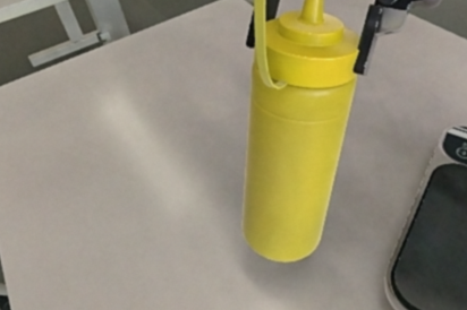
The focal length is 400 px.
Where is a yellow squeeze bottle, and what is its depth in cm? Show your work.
Location: (300, 165)
Endpoints: (246, 159), (336, 170)
Size in the image = √((336 - 246)² + (170 - 159)²) = 91 px
Physical size ≈ 6.0 cm
Distance = focal length × physical size / size in the image = 400 × 6.0 / 91 = 26.4 cm
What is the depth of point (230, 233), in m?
0.362
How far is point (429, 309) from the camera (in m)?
0.265
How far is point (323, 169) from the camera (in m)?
0.247
